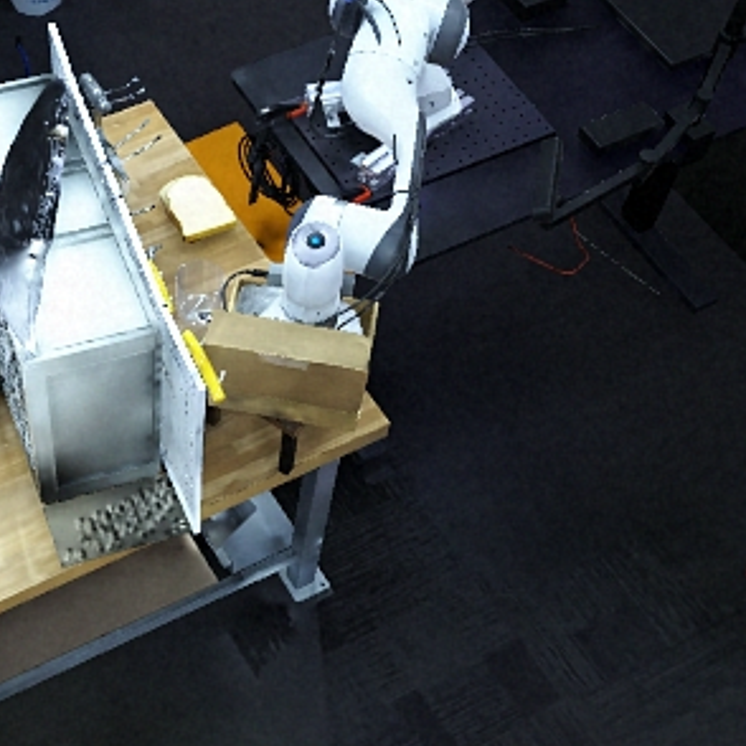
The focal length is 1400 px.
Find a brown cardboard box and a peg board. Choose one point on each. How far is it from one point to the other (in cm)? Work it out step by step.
Brown cardboard box: at (293, 369), depth: about 207.6 cm
Peg board: at (92, 419), depth: about 222.7 cm
Gap across the image: about 31.2 cm
Depth gap = 222.7 - 207.6 = 15.1 cm
Total distance = sqrt(gap across the image^2 + depth gap^2) = sqrt(31.2^2 + 15.1^2) = 34.7 cm
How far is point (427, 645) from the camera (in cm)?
307.7
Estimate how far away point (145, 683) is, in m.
3.024
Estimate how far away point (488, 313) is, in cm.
355.1
